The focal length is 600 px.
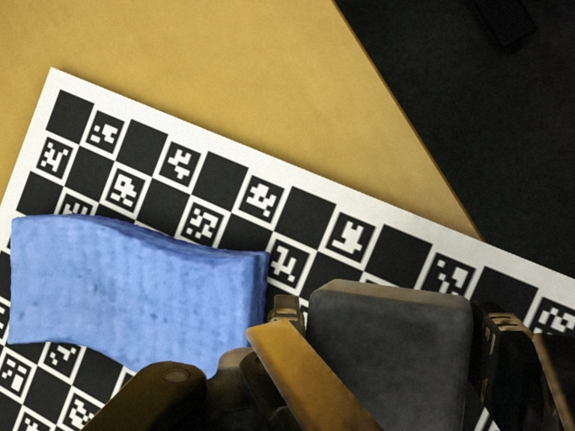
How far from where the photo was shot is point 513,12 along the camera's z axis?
1.080 m

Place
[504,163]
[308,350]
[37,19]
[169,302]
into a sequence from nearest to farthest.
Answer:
[308,350]
[169,302]
[37,19]
[504,163]

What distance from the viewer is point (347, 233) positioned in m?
0.243

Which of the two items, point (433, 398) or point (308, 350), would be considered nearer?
point (308, 350)

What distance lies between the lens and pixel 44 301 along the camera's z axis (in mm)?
254

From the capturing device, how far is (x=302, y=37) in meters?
0.257

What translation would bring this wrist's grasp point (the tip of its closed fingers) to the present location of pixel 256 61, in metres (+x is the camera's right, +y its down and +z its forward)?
(-0.041, -0.100, 0.091)

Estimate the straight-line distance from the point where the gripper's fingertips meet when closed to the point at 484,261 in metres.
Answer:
0.076

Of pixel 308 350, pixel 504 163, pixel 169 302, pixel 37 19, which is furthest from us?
pixel 504 163

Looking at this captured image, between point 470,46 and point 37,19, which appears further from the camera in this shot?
point 470,46

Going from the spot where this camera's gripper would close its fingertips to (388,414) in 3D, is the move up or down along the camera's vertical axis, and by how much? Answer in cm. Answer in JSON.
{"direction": "down", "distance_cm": 1.8}

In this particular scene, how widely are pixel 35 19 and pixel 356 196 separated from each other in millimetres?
184

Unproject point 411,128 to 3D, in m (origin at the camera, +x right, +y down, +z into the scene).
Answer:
(0.050, -0.035, 0.244)

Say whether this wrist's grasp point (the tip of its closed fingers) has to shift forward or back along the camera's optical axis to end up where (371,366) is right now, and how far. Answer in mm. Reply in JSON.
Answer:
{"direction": "back", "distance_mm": 19}

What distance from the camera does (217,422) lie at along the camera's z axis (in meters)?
0.114

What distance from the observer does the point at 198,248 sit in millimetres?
247

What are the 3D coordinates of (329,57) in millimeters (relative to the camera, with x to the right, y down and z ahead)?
(18, -67, 253)

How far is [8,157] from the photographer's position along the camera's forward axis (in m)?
0.295

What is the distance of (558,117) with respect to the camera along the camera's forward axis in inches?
45.14

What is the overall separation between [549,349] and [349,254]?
0.130 meters

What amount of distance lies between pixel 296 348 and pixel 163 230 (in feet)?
0.539

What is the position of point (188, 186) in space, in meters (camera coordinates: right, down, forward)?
(-0.044, -0.013, 0.261)

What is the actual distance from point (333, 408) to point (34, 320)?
0.200m

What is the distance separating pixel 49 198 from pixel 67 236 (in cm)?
4.1

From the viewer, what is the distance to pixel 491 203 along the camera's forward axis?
117.6cm

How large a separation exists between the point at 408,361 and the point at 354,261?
94mm

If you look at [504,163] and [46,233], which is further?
[504,163]
